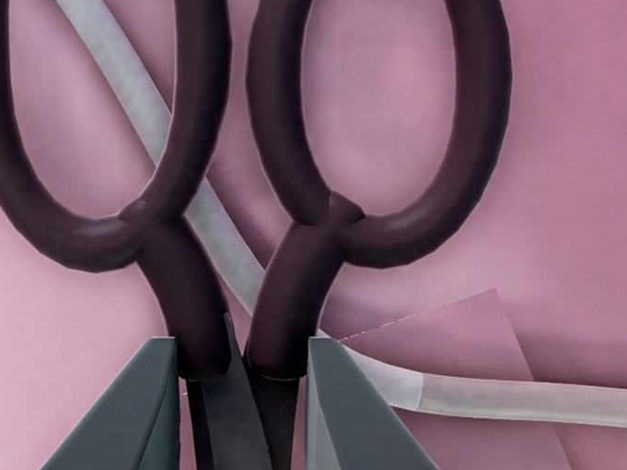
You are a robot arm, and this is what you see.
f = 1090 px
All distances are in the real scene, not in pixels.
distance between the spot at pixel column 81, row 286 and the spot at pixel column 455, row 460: 5.3 cm
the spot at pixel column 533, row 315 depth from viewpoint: 14.2 cm
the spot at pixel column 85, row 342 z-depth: 13.9 cm
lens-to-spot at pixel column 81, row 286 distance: 13.8 cm
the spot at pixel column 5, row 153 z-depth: 10.8 cm
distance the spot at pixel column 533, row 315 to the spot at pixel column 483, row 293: 0.7 cm
